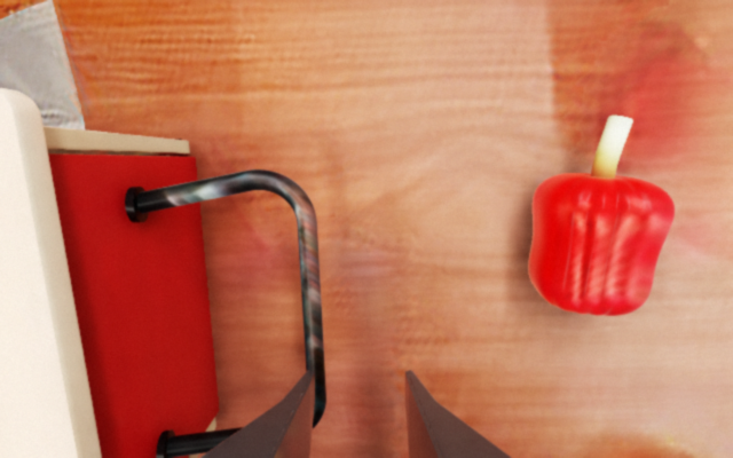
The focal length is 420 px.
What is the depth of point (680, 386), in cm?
20.0
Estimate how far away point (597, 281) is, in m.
0.156
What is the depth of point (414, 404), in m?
0.136
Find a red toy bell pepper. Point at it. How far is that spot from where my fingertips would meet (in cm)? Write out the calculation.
Where the fingertips would meet: at (359, 385), depth ≈ 16.0 cm
Red toy bell pepper: at (581, 234), depth ≈ 15.3 cm
Ahead = object depth - fingertip depth = 15.3 - 16.0 = -0.7 cm
Right of the fingertips ≈ 8.1 cm
Down from the fingertips ≈ -5.8 cm
Distance = √(ahead² + right² + down²) = √((-0.7)² + 8.1² + (-5.8)²) = 10.0 cm
